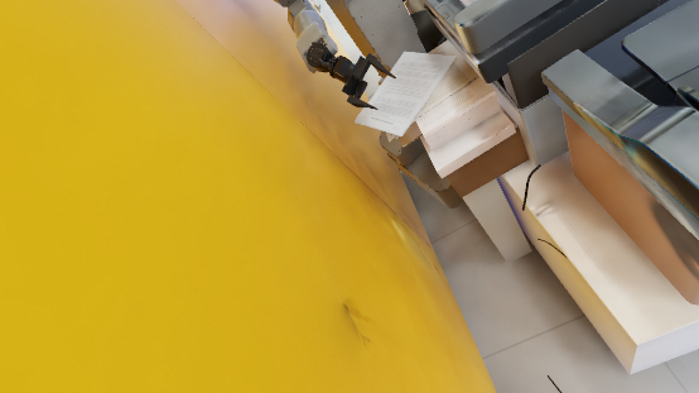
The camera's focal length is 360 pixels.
Which one is more in the foreground, pixel (500, 22) or pixel (451, 90)?
Answer: Pixel (500, 22) is nearer the lens.
Which sits in front relative to the camera, pixel (351, 9) or pixel (608, 102)?
Answer: That's pixel (608, 102).
Tell me which of pixel (635, 110) and pixel (684, 287) sits nearer to the lens.
Answer: Pixel (635, 110) is closer.
How far is pixel (591, 17) from me, looking through this camera?
Answer: Approximately 695 millimeters.
